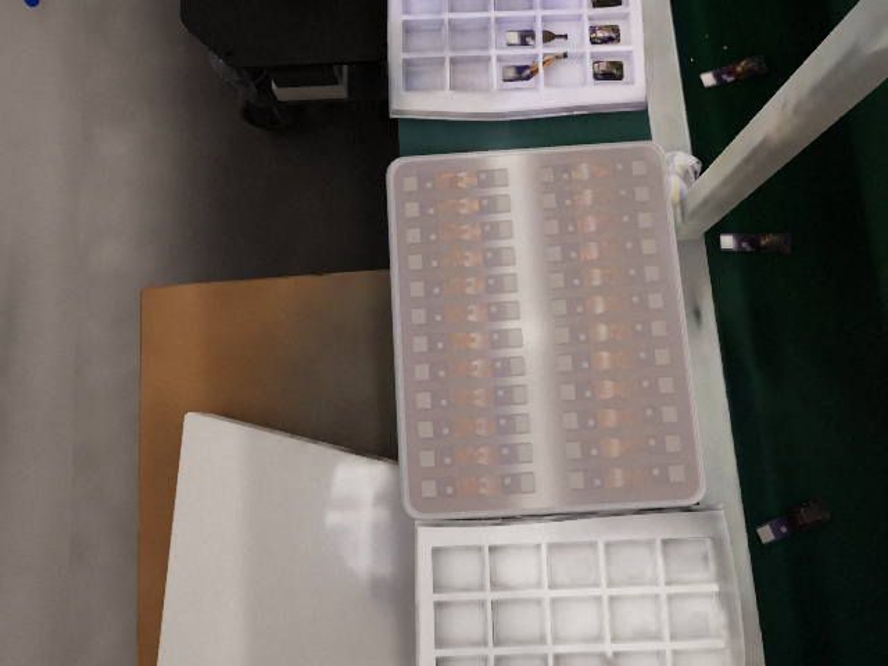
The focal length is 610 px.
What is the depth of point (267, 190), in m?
1.578
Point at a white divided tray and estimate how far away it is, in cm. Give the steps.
Position in the image: (440, 46)
Edges: (388, 60), (643, 60)
Size in pixels = 643 − 388 = 255 px
Actual size ≈ 32.7 cm
Depth = focal length × actual size / size in pixels = 610 × 32.7 / 255 = 78.2 cm
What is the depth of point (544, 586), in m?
0.636
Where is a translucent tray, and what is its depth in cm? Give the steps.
Position in the image: (593, 296)
Edges: (535, 148), (555, 511)
Size in pixels = √((555 − 535)² + (511 − 148)²) = 364 px
Actual size ≈ 39.9 cm
Depth = focal length × actual size / size in pixels = 610 × 39.9 / 364 = 66.9 cm
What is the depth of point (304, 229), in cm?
155.9
